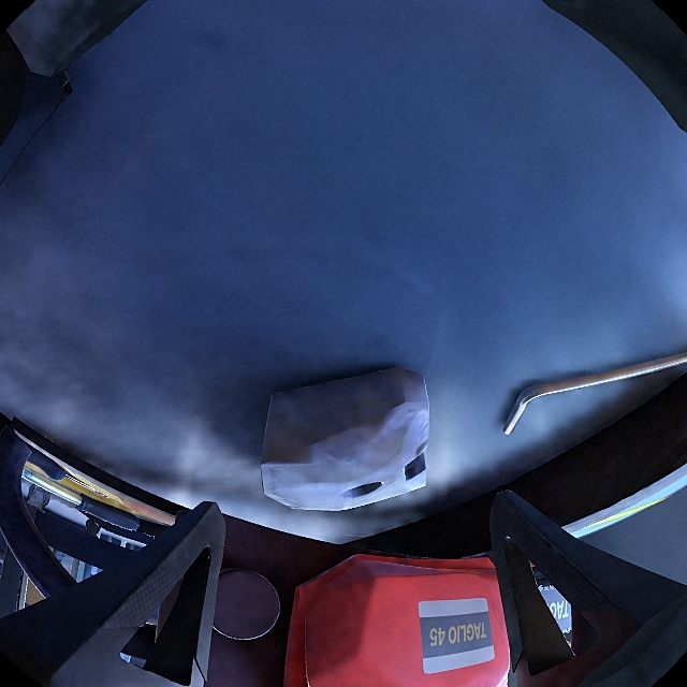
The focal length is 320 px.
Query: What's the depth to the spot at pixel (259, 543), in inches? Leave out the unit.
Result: 5.7
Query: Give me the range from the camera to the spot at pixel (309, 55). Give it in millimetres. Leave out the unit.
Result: 35
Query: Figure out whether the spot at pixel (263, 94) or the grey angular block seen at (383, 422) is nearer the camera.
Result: spot at pixel (263, 94)
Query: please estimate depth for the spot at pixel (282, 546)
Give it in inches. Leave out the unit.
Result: 5.8
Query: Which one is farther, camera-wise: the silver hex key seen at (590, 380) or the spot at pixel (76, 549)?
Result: spot at pixel (76, 549)
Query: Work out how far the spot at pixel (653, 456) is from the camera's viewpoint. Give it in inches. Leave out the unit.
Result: 3.8
